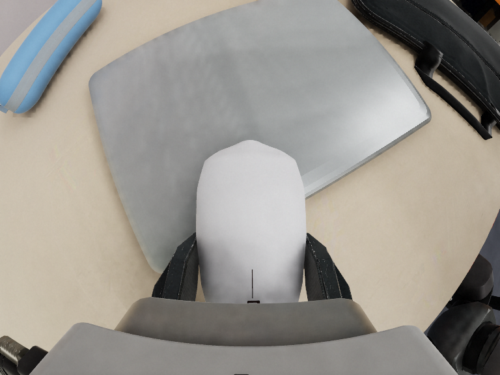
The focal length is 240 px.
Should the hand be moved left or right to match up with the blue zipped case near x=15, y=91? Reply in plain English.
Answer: Left.
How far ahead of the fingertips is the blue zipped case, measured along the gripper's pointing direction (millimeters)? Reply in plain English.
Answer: The blue zipped case is 103 mm ahead.
